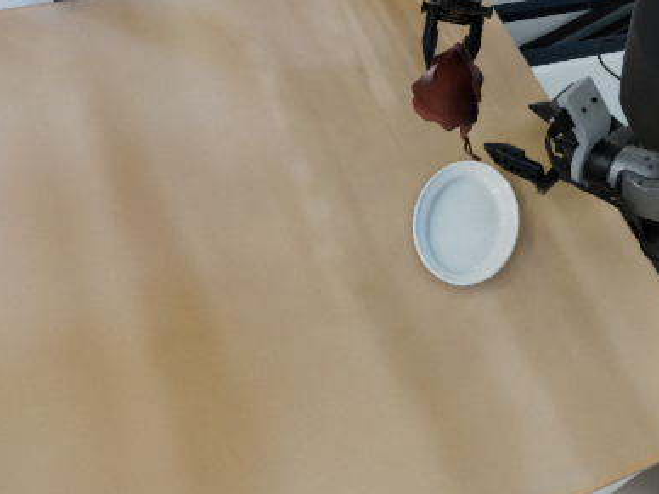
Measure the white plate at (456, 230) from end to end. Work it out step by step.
Physical size ≈ 13.1 cm
Edges: (412, 223), (519, 223)
Size in the image = 519 - 412 = 107 px
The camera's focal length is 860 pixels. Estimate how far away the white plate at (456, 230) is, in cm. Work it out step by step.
Distance from the camera = focal length × physical size / size in the image = 860 × 13.1 / 107 = 105.3 cm
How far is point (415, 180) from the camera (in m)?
1.071
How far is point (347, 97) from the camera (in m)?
1.131
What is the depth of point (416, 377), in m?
0.917
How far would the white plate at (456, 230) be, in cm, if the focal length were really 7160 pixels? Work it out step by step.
Distance from the camera = focal length × physical size / size in the image = 7160 × 13.1 / 107 = 876.6 cm
